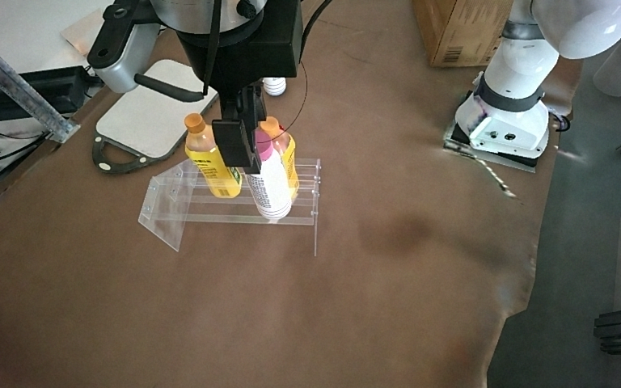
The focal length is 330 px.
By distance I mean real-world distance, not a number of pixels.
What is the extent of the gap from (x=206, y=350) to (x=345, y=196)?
43.7 centimetres

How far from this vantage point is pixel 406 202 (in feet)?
2.533

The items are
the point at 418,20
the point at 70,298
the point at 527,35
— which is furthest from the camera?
the point at 418,20

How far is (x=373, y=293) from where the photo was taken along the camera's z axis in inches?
26.74

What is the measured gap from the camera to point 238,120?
294mm

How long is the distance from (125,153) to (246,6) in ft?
2.530

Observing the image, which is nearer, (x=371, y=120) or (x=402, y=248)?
(x=402, y=248)

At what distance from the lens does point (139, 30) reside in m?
0.271

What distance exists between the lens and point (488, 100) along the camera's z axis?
2.420 ft

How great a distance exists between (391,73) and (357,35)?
0.625 ft

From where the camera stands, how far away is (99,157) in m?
0.841

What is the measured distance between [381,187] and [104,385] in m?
0.691

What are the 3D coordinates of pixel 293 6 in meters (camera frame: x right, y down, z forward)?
(-0.014, -0.157, 0.276)

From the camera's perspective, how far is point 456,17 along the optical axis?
825 mm

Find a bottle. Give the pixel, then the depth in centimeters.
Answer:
(265,197), 50.3 centimeters

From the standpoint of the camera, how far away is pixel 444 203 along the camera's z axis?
0.768m

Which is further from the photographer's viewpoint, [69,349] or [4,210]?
[4,210]

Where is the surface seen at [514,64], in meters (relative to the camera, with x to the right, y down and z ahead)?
(0.402, -0.255, 0.649)
